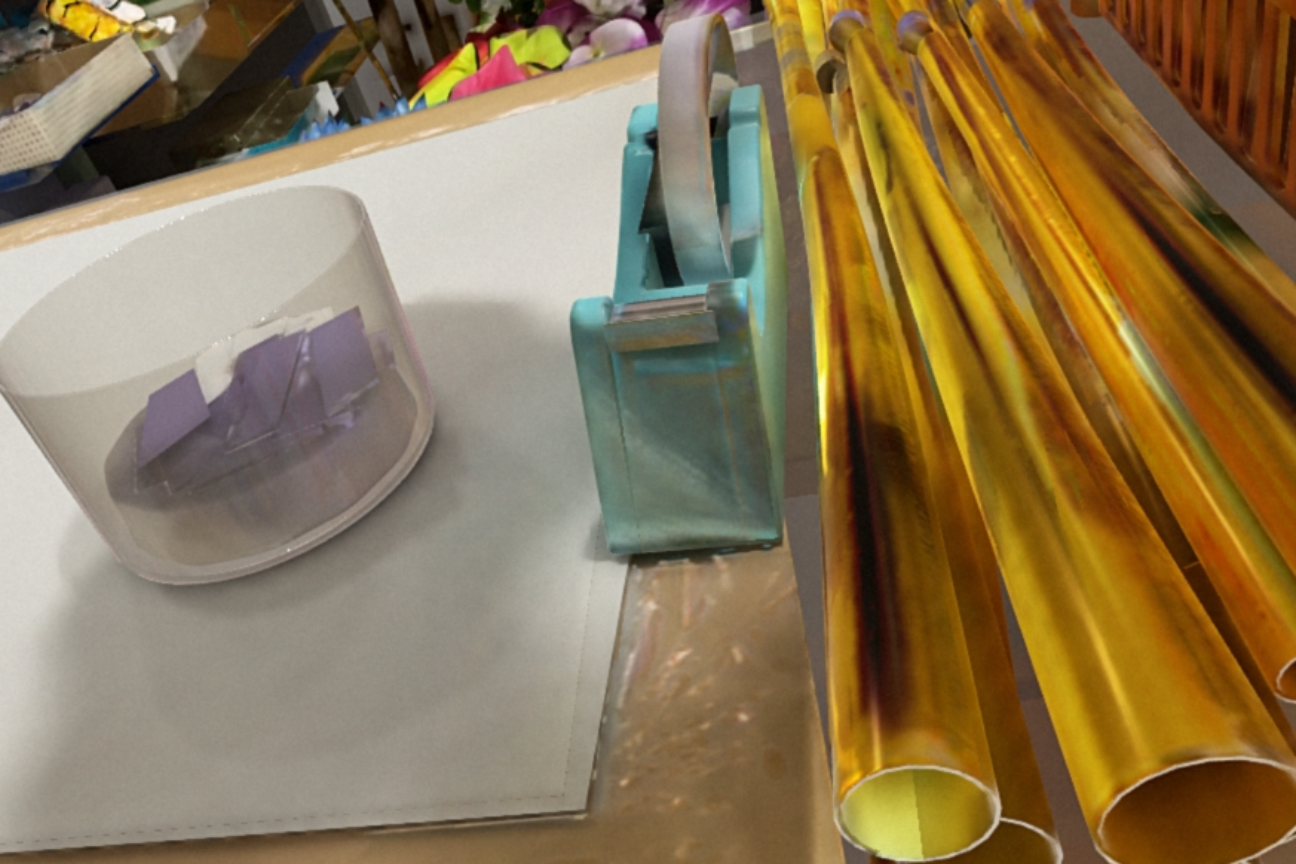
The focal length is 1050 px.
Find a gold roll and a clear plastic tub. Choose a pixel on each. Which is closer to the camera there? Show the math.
Gold roll: pixel (1280, 371), depth ≈ 17.4 cm
Clear plastic tub: pixel (284, 318), depth ≈ 29.8 cm
Compare the depths: 17.4 < 29.8
Answer: gold roll
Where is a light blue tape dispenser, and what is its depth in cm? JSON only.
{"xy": [661, 446], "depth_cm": 27.0}
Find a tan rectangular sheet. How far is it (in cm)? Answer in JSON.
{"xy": [717, 823], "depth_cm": 22.5}
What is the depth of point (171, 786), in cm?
27.7
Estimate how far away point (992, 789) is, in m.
0.132
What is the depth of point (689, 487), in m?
0.276
